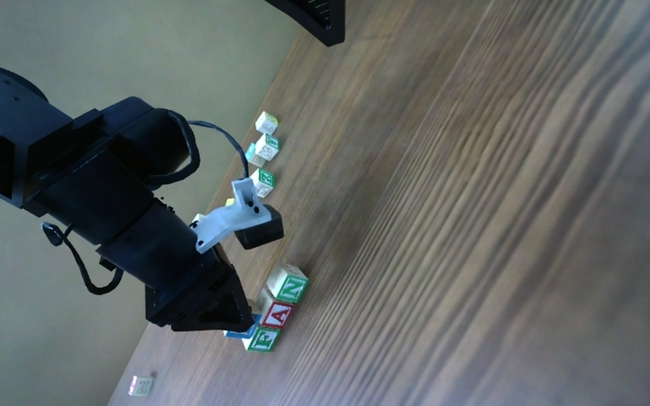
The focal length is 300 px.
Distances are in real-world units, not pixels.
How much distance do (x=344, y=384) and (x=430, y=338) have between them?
88 mm

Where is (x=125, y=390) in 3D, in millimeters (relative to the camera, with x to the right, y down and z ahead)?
(-457, 429, 682)

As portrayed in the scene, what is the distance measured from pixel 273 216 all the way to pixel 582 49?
0.260m

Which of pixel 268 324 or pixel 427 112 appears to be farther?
pixel 268 324

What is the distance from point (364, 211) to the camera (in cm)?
30.4

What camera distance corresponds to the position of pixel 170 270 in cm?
24.0

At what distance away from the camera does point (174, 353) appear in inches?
21.34

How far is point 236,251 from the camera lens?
1.648 ft

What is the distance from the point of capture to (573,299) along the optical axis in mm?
158

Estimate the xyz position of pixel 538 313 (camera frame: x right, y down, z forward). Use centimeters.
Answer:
(12.0, 6.2, 16.7)

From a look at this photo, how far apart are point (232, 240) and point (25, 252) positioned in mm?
421

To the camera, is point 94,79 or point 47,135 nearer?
point 47,135

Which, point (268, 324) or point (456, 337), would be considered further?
point (268, 324)

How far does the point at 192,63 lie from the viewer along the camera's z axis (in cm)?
61.6

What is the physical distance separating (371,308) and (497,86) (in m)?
0.209

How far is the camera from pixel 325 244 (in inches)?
13.05

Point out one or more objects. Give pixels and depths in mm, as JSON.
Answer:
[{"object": "alphabet block", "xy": [250, 331], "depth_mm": 313}]

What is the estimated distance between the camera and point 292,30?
69.0 centimetres
